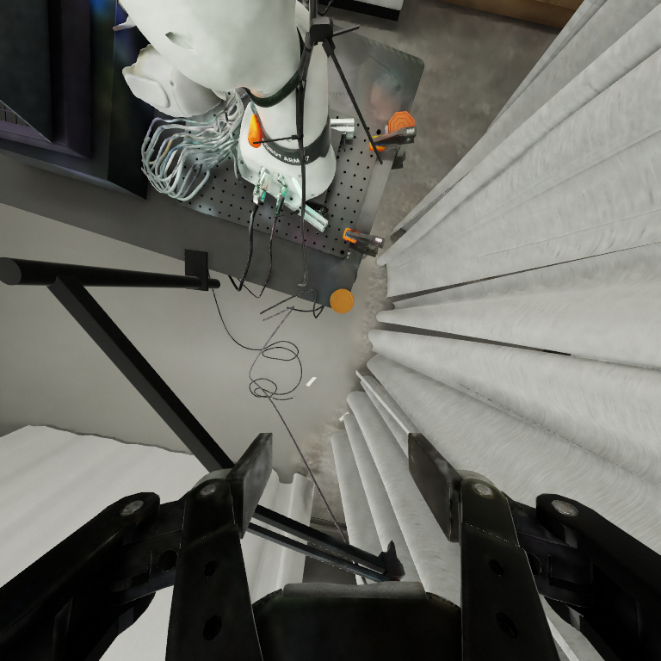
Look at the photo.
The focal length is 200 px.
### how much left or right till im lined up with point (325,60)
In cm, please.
left 1cm

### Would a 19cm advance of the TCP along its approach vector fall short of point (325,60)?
nope

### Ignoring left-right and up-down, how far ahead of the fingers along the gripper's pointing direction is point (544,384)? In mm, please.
238mm

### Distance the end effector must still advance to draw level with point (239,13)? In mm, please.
16mm

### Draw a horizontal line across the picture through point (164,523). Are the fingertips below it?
nope

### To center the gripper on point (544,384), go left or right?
right

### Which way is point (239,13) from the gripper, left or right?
left

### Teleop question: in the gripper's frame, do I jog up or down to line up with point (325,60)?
up

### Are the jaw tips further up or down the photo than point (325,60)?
down

